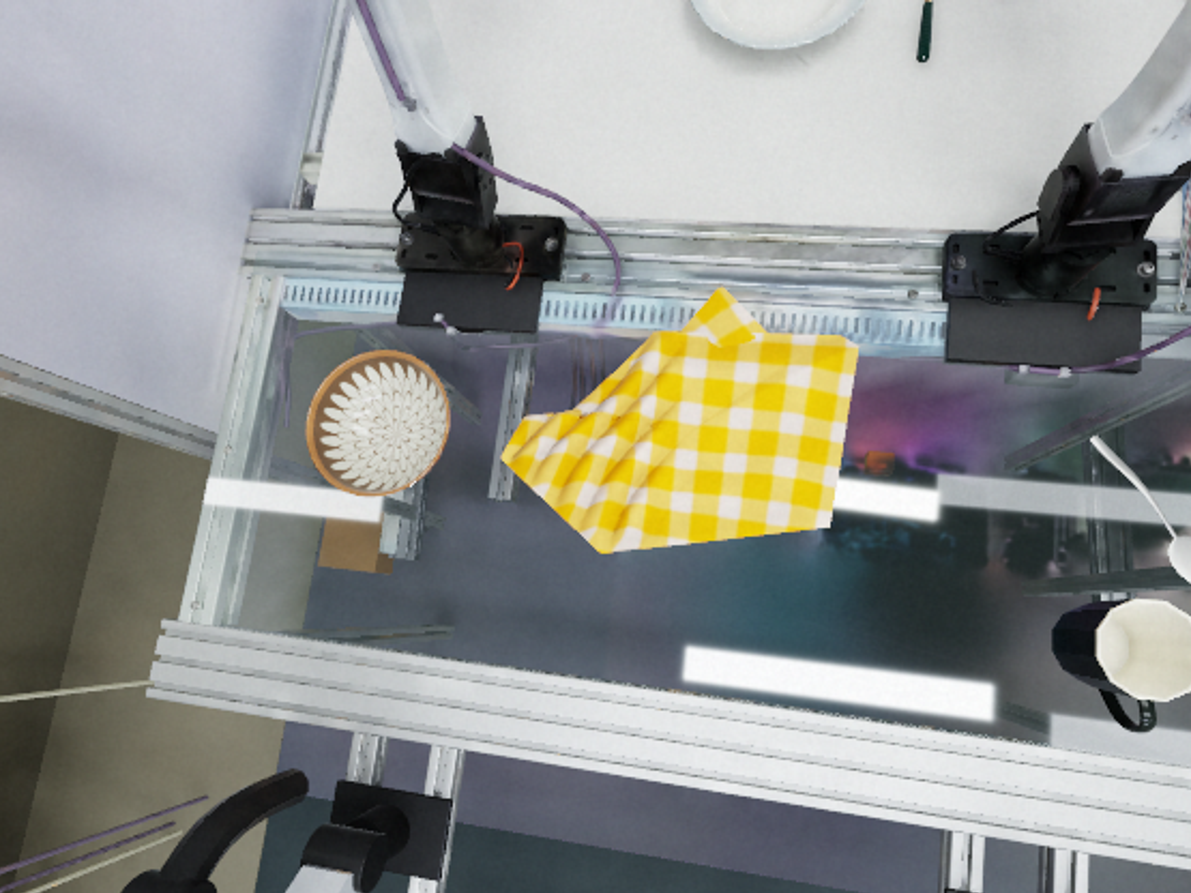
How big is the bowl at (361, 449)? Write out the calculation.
True size ~ 15.9 cm
Opposite edges: (378, 350), (378, 495)
Apparent size = 495 - 350 = 145 px
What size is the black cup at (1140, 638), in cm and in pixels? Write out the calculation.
True size ~ 9.1 cm
Opposite edges: (1094, 686), (1173, 605)
Apparent size = sqrt((1173 - 1094)**2 + (686 - 605)**2) = 113 px
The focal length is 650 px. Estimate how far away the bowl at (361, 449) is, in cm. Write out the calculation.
Distance = focal length * true size / apparent size = 650 * 15.9 / 145 = 71.3 cm
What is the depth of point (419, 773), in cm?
143.6
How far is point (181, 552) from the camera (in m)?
1.597
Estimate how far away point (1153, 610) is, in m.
0.553
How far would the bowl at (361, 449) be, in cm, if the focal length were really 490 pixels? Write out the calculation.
Distance = focal length * true size / apparent size = 490 * 15.9 / 145 = 53.7 cm
